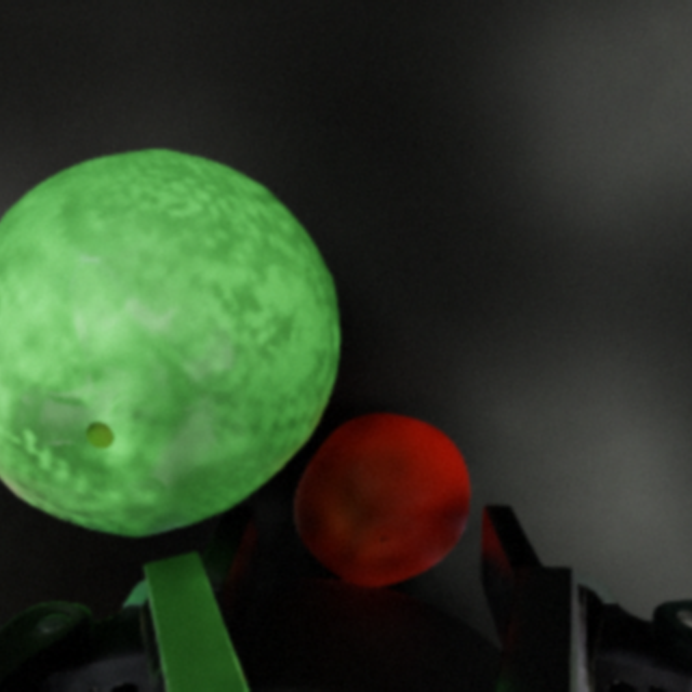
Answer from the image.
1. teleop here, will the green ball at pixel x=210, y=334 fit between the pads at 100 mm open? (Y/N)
Y
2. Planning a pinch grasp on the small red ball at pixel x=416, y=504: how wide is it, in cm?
Roughly 4.5 cm
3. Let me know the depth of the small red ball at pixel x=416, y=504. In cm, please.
Roughly 14.9 cm
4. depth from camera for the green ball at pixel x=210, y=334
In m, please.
Roughly 0.099 m
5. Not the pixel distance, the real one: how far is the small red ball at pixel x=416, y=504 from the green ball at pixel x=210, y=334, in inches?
Roughly 2.9 in
